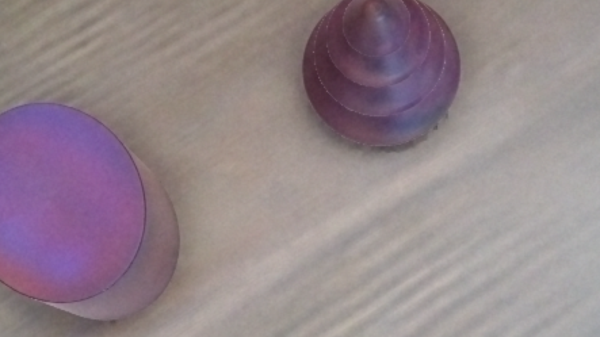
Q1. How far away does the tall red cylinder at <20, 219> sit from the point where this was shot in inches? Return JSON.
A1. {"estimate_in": 10.7}

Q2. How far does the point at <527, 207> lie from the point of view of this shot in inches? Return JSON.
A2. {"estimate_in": 12.0}

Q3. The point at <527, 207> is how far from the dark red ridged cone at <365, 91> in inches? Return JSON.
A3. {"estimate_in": 1.9}

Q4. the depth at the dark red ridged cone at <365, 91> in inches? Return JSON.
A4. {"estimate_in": 11.3}

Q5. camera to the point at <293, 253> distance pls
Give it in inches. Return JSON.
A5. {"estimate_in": 12.1}

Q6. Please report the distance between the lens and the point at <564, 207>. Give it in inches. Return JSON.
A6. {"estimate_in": 12.0}

